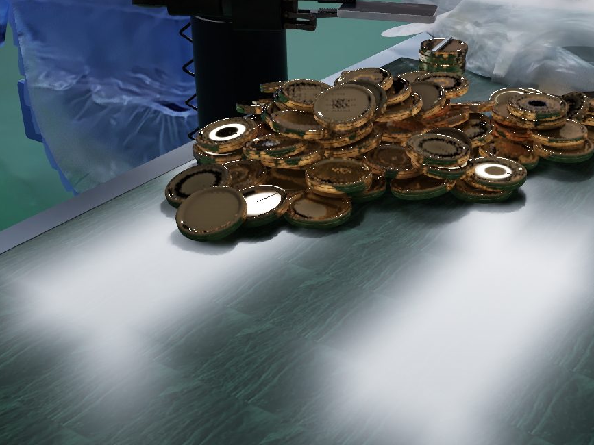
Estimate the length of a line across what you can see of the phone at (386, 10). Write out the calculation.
Actual span ≈ 16.4 cm
Endpoints: (337, 8), (437, 14)
Span in the image = √((437 − 337)² + (14 − 8)²) = 100 px
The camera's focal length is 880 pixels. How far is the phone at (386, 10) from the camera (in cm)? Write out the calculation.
Distance from the camera = focal length × actual span / span in the image = 880 × 16.4 / 100 = 144.3 cm
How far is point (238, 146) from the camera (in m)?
1.028
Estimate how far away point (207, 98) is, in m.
1.670
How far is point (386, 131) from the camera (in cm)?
107.3
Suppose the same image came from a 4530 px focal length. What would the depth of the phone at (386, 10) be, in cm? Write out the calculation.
Distance from the camera = focal length × actual span / span in the image = 4530 × 16.4 / 100 = 742.9 cm
